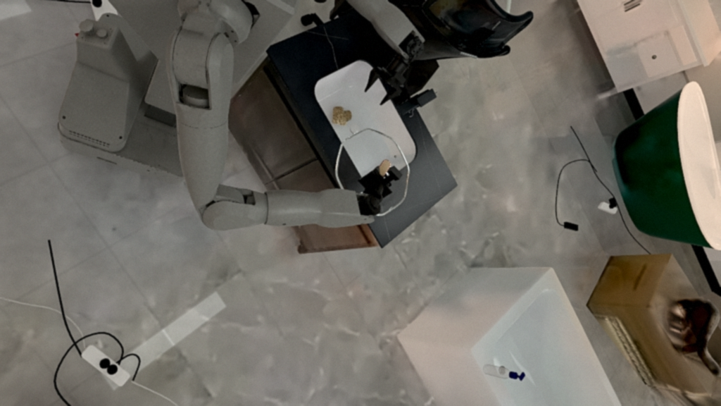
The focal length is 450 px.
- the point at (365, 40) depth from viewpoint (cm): 176
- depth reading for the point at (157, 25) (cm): 110
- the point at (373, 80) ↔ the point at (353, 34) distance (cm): 30
